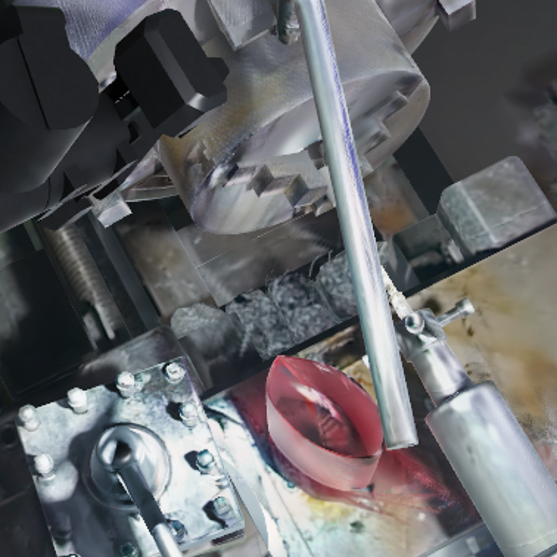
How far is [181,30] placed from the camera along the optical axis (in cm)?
73.6

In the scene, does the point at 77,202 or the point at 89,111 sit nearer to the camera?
the point at 89,111

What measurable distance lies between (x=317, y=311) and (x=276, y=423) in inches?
12.92

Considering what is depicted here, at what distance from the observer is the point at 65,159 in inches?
29.27

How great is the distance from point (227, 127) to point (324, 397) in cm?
25.9

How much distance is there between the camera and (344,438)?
1179 millimetres

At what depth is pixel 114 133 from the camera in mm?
769

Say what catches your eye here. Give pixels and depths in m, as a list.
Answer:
- red cup [344, 428]: 1.182 m
- tailstock drill chuck [417, 345]: 1.067 m
- long metal bar [385, 358]: 0.846 m

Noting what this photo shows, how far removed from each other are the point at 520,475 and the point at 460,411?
0.065 m

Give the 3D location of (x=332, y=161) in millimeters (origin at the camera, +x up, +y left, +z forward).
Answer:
(77, -35, 881)

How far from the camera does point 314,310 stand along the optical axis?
4.661 feet

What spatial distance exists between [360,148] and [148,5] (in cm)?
22.7

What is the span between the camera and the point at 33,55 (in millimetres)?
663

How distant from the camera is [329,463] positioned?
3.560 ft

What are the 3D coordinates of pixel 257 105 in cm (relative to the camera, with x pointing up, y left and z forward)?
(13.4, 1.6, 103.9)

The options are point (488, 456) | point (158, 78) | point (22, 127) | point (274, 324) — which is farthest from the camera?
point (274, 324)

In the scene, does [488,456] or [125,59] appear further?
[488,456]

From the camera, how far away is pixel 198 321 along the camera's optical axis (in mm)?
1424
